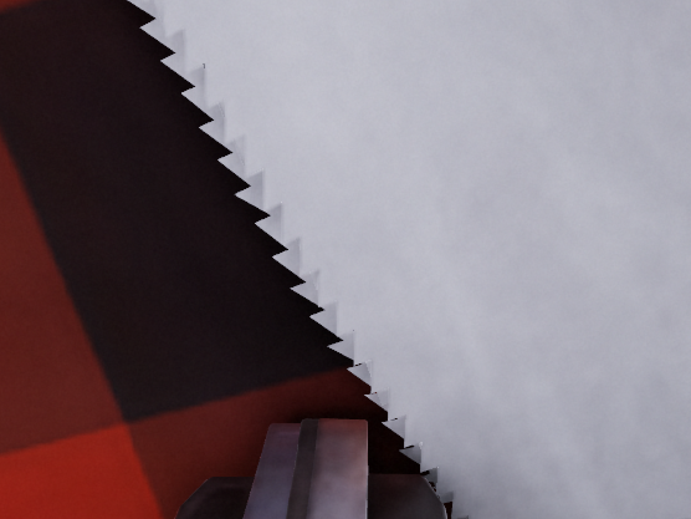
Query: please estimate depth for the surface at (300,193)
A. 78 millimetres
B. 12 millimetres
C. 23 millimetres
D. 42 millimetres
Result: A
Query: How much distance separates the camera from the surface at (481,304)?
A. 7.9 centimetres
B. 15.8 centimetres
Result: A
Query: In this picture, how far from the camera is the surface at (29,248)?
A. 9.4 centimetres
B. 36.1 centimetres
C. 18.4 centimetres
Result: A
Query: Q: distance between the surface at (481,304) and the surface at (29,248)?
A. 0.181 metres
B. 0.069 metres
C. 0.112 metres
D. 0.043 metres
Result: D
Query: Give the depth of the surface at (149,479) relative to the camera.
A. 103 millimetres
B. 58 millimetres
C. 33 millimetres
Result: A
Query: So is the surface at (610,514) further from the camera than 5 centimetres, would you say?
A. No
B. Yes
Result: B
